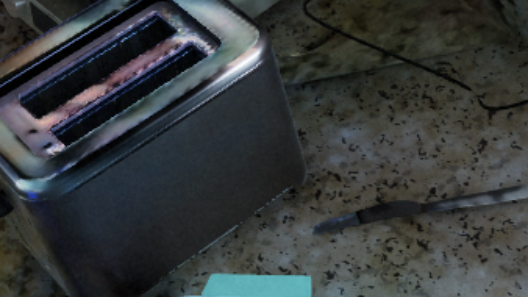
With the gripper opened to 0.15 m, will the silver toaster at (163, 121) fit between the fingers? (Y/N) N
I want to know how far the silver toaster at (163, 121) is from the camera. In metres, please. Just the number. 1.27
